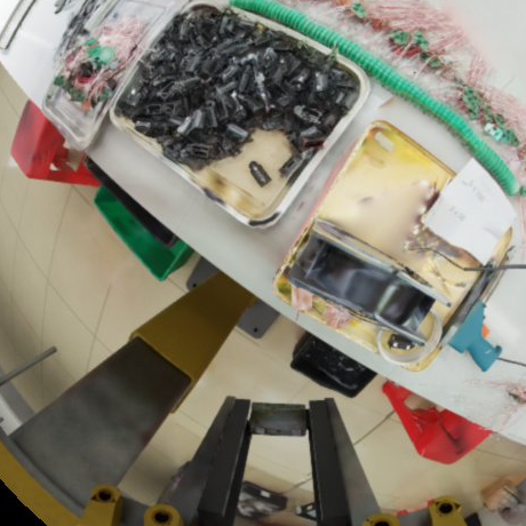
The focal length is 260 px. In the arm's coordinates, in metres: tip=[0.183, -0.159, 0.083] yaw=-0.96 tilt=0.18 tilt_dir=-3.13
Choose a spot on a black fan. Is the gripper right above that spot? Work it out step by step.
Black fan: pixel (360, 275)
Spot straight below the gripper: (302, 295)
Error right in the picture ≈ 0.045 m
Error up in the picture ≈ 0.054 m
Picture right, in the arm's axes = (cos(yaw), sin(yaw)) = (cos(-0.96), sin(-0.96)) = (0.574, -0.819)
Picture up, in the arm's axes = (-sin(yaw), cos(yaw)) = (0.819, 0.574)
Move = error right * picture right + error up * picture up = 0.045 * (0.574, -0.819) + 0.054 * (0.819, 0.574) = (0.070, -0.006) m
Target = tip + move = (0.183, -0.159) + (0.070, -0.006) = (0.253, -0.165) m
Length of the move = sqrt(0.070^2 + (-0.006)^2) = 0.070 m
Lined up (within 0.02 m)? 0.070 >= 0.02, so no
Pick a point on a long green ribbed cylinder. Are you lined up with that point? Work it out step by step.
Long green ribbed cylinder: pixel (397, 44)
Spot straight below the gripper: (302, 295)
Error right in the picture ≈ 0.131 m
Error up in the picture ≈ 0.327 m
Picture right, in the arm's axes = (cos(yaw), sin(yaw)) = (cos(-0.96), sin(-0.96)) = (0.574, -0.819)
Picture up, in the arm's axes = (-sin(yaw), cos(yaw)) = (0.819, 0.574)
Move = error right * picture right + error up * picture up = 0.131 * (0.574, -0.819) + 0.327 * (0.819, 0.574) = (0.343, 0.080) m
Target = tip + move = (0.183, -0.159) + (0.343, 0.080) = (0.526, -0.079) m
Length of the move = sqrt(0.343^2 + 0.080^2) = 0.352 m
Lined up (within 0.02 m)? 0.352 >= 0.02, so no
